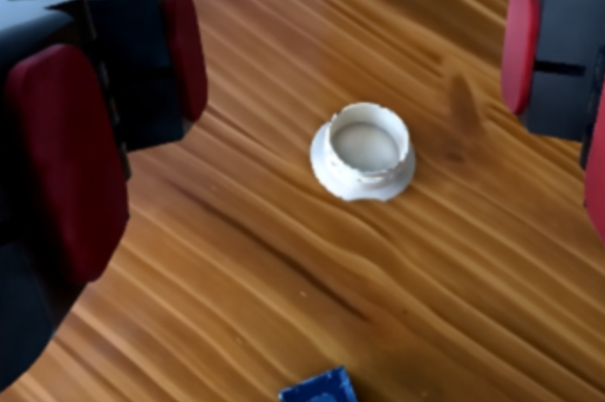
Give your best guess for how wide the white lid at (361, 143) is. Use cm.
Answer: 6.8 cm.
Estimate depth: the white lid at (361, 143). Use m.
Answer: 0.315 m.
